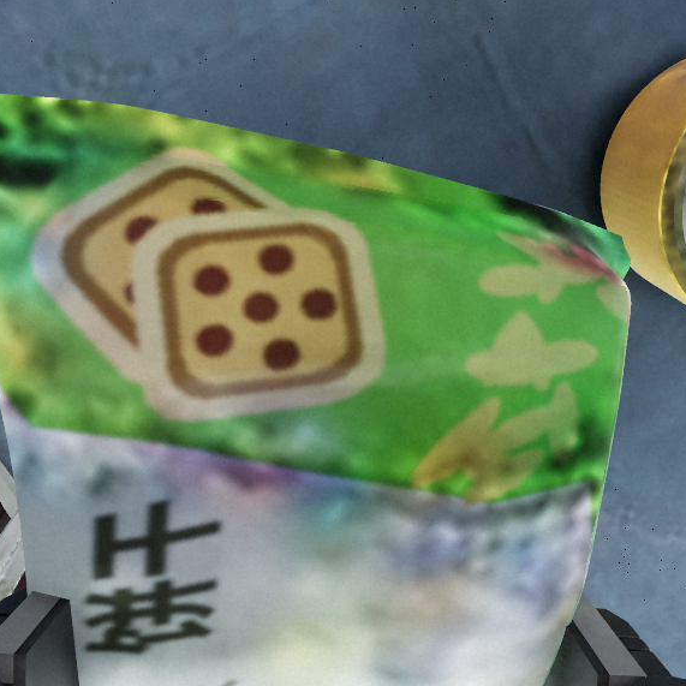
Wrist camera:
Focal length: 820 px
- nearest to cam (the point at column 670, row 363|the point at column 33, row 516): The point at column 33, row 516.
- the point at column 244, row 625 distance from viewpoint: 11.7 centimetres.
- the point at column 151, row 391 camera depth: 10.3 centimetres.
